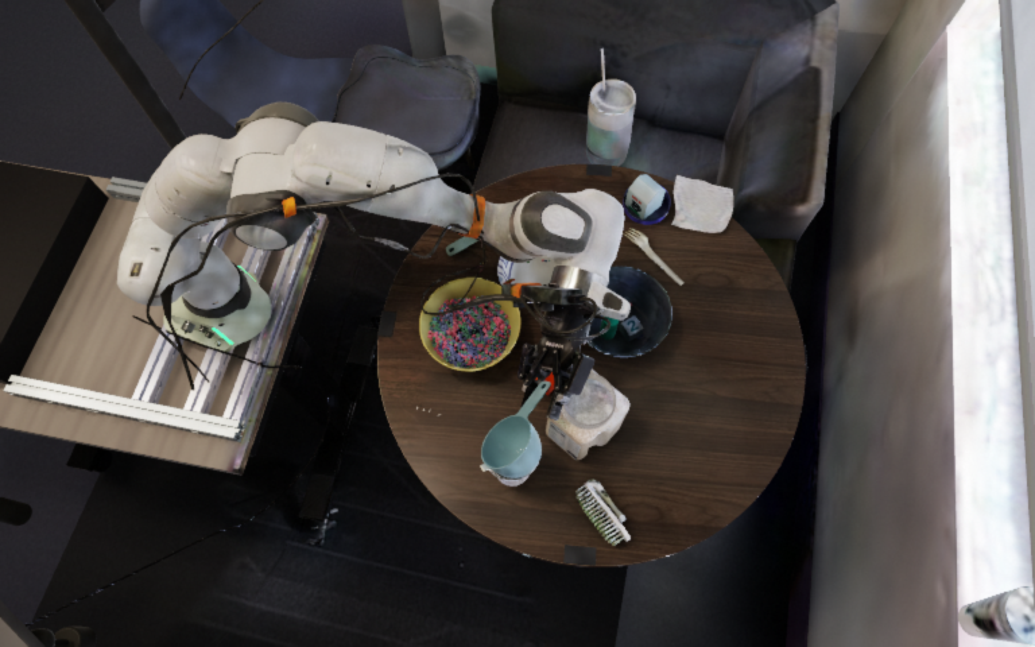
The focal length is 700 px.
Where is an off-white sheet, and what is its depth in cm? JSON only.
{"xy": [713, 217], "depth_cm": 136.7}
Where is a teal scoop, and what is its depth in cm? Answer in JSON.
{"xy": [519, 452], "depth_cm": 108.8}
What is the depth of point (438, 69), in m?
2.29
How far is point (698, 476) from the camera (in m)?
1.17
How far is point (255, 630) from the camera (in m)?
2.08
